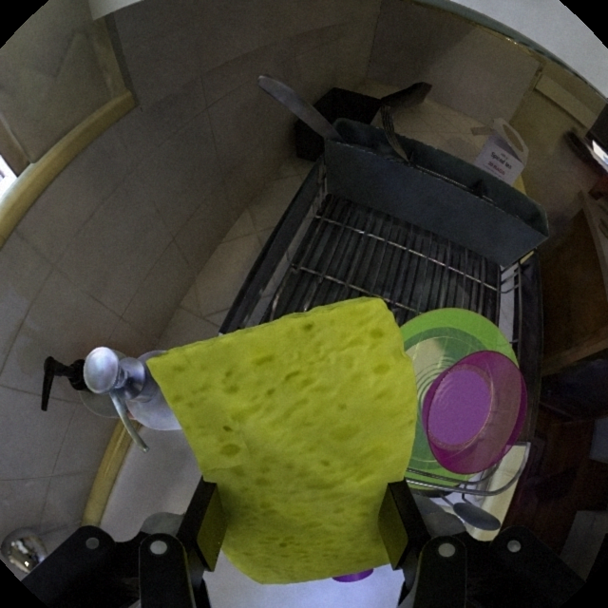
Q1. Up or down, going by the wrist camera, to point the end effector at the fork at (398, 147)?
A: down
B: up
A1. B

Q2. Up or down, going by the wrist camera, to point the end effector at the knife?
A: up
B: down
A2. A

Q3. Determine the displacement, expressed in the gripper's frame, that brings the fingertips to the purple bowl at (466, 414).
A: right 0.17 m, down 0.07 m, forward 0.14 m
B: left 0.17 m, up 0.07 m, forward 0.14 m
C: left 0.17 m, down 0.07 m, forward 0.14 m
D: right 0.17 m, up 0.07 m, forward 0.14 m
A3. A

